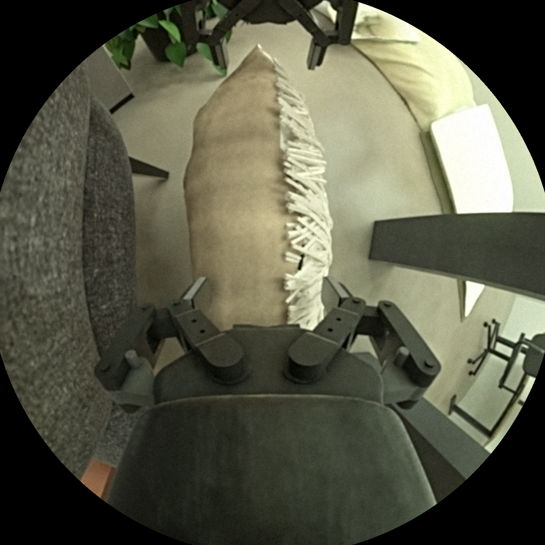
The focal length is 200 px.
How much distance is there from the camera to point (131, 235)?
0.656 feet

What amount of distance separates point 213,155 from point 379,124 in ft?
2.74

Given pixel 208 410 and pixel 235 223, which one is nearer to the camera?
pixel 208 410

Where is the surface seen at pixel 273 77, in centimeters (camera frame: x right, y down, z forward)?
(0.1, -19.1, 12.4)

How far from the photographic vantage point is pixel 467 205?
582mm

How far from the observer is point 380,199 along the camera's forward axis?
0.61 meters

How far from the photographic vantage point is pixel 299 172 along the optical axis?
0.14 meters

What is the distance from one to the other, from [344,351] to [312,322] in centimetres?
10.8

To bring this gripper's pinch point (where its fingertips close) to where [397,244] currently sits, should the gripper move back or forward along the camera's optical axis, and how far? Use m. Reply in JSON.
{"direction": "forward", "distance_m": 0.338}

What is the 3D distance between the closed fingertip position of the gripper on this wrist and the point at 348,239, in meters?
0.53

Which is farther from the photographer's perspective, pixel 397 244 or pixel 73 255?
pixel 397 244

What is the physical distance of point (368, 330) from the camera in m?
0.10

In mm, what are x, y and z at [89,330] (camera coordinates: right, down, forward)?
(-152, 48, 107)

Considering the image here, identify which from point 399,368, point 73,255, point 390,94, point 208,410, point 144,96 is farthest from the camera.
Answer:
point 390,94

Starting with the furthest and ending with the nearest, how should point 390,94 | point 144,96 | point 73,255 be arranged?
point 390,94 > point 144,96 > point 73,255

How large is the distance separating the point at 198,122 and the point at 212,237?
0.397ft

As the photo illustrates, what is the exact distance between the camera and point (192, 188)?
143mm

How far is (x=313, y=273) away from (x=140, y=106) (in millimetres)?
818

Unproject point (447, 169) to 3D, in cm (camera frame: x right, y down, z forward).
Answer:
(80.7, -47.6, 55.1)

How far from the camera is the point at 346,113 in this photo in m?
0.53

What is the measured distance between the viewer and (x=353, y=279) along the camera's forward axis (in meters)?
0.63

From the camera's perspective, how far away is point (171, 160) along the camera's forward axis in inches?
18.54

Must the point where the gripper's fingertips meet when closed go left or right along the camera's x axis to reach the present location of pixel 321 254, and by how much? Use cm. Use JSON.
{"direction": "right", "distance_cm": 4.7}

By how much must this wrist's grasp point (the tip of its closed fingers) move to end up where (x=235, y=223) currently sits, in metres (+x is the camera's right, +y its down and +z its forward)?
(-0.021, -0.044, -0.021)

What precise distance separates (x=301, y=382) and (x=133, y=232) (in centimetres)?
25.8

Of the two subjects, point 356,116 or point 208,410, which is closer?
point 208,410

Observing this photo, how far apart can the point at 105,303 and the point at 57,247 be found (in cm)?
9.5
